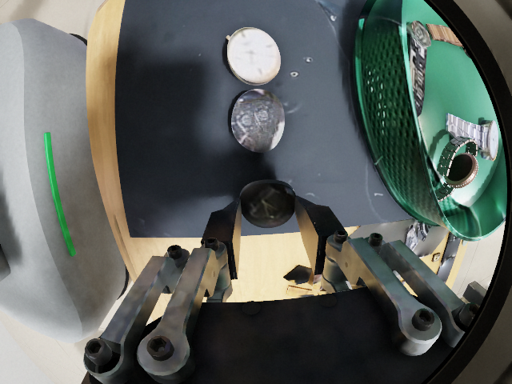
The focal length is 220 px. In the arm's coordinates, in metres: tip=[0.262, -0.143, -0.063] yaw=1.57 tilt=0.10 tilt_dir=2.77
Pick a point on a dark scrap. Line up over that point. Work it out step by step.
Dark scrap: at (301, 271)
Spot straight below the gripper: (264, 191)
Error right in the picture ≈ 0.029 m
Error up in the picture ≈ -0.074 m
Picture right, in the arm's axes = (cos(yaw), sin(yaw)) = (cos(1.57), sin(1.57)) = (0.001, 1.000)
Picture up, in the arm's axes = (-sin(yaw), cos(yaw)) = (-1.000, 0.001)
Move = error right × picture right + error up × picture up = 0.029 × (0.001, 1.000) + (-0.074) × (-1.000, 0.001) = (0.074, 0.029) m
Target = tip + move = (0.262, -0.143) + (0.074, 0.029) = (0.336, -0.114) m
Length of the move = √(0.074² + 0.029²) = 0.079 m
Already lined up (within 0.02 m)? 0.079 ≥ 0.02, so no
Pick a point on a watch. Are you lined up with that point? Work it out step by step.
Watch: at (252, 51)
Spot straight below the gripper: (264, 191)
Error right in the picture ≈ -0.004 m
Error up in the picture ≈ 0.098 m
Picture right, in the arm's axes = (cos(yaw), sin(yaw)) = (cos(1.57), sin(1.57)) = (0.001, 1.000)
Picture up, in the arm's axes = (-sin(yaw), cos(yaw)) = (-1.000, 0.001)
Move = error right × picture right + error up × picture up = -0.004 × (0.001, 1.000) + 0.098 × (-1.000, 0.001) = (-0.098, -0.004) m
Target = tip + move = (0.262, -0.143) + (-0.098, -0.004) = (0.164, -0.147) m
Length of the move = √((-0.098)² + (-0.004)²) = 0.098 m
Lined up (within 0.02 m)? 0.098 ≥ 0.02, so no
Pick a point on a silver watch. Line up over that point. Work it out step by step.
Silver watch: at (482, 138)
Spot straight below the gripper: (264, 191)
Error right in the picture ≈ 0.242 m
Error up in the picture ≈ 0.048 m
Picture right, in the arm's axes = (cos(yaw), sin(yaw)) = (cos(1.57), sin(1.57)) = (0.001, 1.000)
Picture up, in the arm's axes = (-sin(yaw), cos(yaw)) = (-1.000, 0.001)
Move = error right × picture right + error up × picture up = 0.242 × (0.001, 1.000) + 0.048 × (-1.000, 0.001) = (-0.048, 0.242) m
Target = tip + move = (0.262, -0.143) + (-0.048, 0.242) = (0.214, 0.099) m
Length of the move = √((-0.048)² + 0.242²) = 0.247 m
Already lined up (within 0.02 m)? 0.247 ≥ 0.02, so no
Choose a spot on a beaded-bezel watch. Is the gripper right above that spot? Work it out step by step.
Beaded-bezel watch: at (456, 173)
Spot straight below the gripper: (264, 191)
Error right in the picture ≈ 0.174 m
Error up in the picture ≈ 0.013 m
Picture right, in the arm's axes = (cos(yaw), sin(yaw)) = (cos(1.57), sin(1.57)) = (0.001, 1.000)
Picture up, in the arm's axes = (-sin(yaw), cos(yaw)) = (-1.000, 0.001)
Move = error right × picture right + error up × picture up = 0.174 × (0.001, 1.000) + 0.013 × (-1.000, 0.001) = (-0.013, 0.174) m
Target = tip + move = (0.262, -0.143) + (-0.013, 0.174) = (0.249, 0.031) m
Length of the move = √((-0.013)² + 0.174²) = 0.174 m
Lined up (within 0.02 m)? 0.174 ≥ 0.02, so no
